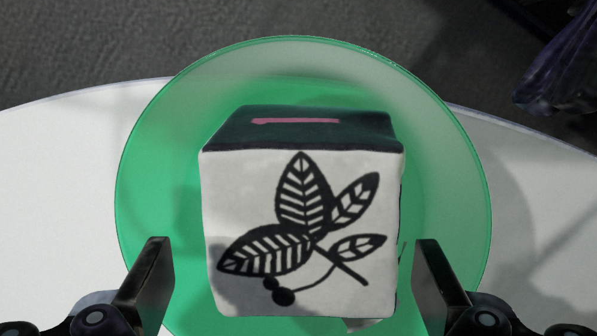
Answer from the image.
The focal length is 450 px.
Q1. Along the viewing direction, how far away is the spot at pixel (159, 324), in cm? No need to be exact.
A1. 14 cm

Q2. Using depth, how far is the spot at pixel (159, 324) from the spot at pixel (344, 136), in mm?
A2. 93 mm

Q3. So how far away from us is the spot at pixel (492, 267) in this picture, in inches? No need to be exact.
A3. 10 in

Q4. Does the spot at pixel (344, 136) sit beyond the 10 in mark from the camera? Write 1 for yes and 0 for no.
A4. 0

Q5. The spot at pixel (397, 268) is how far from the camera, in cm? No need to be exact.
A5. 18 cm

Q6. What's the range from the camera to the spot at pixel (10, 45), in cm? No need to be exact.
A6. 103 cm

